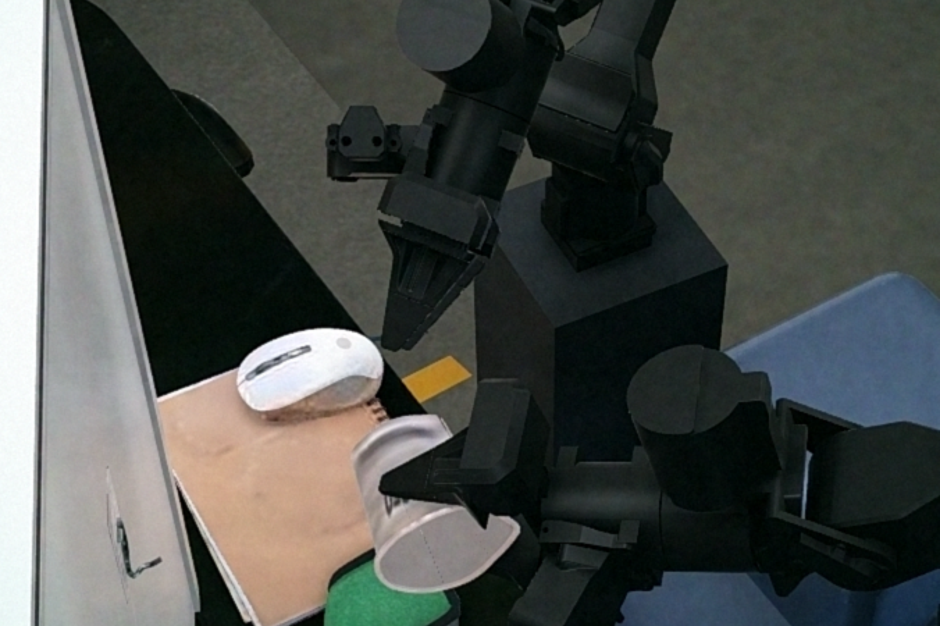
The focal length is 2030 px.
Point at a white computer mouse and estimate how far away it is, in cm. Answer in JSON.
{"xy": [317, 369], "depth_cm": 136.1}
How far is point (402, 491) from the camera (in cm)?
107.8
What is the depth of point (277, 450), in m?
1.36
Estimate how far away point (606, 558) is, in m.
1.03
